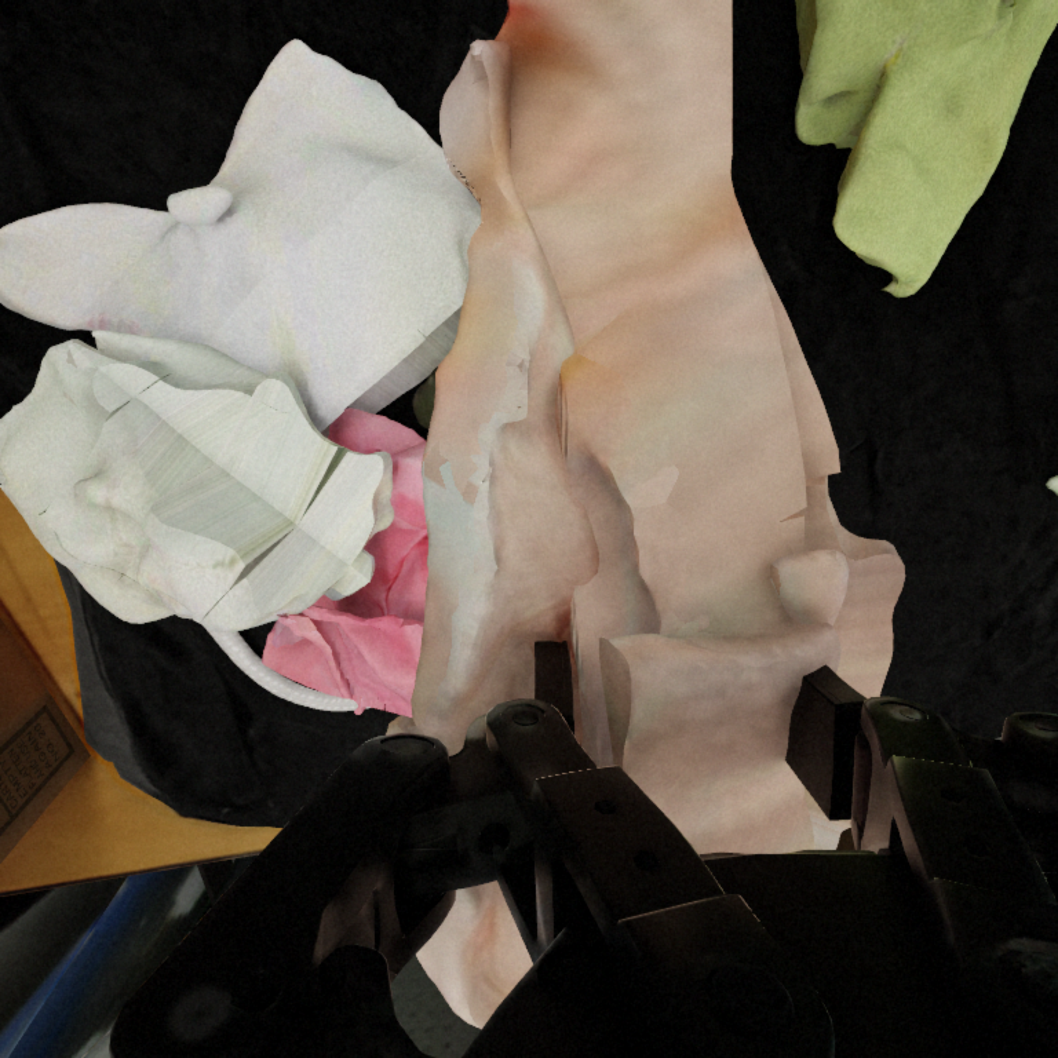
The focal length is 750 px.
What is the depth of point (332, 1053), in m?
0.070
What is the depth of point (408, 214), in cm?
32.7
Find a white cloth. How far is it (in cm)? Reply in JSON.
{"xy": [124, 464], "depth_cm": 30.1}
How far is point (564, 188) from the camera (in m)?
0.153
